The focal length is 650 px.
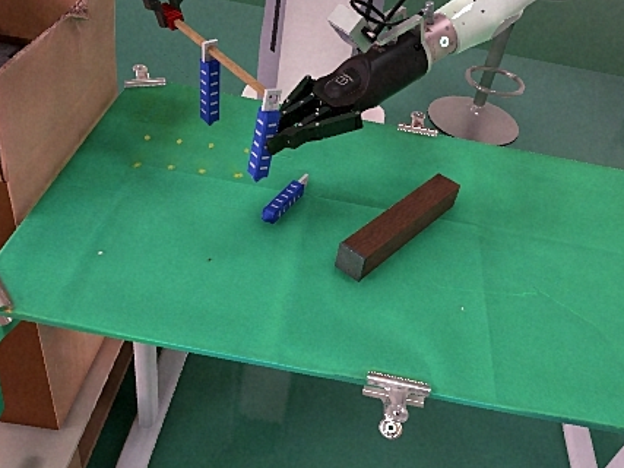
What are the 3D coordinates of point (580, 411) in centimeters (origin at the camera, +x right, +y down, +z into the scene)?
(32.0, 21.1, 75.8)

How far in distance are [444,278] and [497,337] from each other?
0.115m

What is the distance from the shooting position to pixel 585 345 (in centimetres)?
84.2

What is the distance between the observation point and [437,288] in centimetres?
88.6

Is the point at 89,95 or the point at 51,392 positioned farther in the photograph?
the point at 51,392

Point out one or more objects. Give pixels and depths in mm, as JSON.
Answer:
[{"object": "sleeve", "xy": [402, 230], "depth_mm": 905}, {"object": "blue block", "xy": [266, 117], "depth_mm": 773}]

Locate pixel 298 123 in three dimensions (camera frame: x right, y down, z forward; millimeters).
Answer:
(-16, -137, 803)

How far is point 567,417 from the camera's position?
749 millimetres

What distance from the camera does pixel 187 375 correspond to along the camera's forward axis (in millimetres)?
1534

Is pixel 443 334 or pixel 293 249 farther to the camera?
pixel 293 249

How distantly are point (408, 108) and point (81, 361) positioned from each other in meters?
1.832

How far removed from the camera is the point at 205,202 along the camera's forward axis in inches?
37.74

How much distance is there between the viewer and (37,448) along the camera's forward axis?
3.835 feet

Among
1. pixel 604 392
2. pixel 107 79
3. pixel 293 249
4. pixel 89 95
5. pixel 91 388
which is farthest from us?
pixel 91 388

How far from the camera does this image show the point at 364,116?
76.10 inches

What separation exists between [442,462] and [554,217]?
26.73 inches

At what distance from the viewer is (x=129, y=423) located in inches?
55.81

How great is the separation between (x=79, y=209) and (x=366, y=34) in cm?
46.1
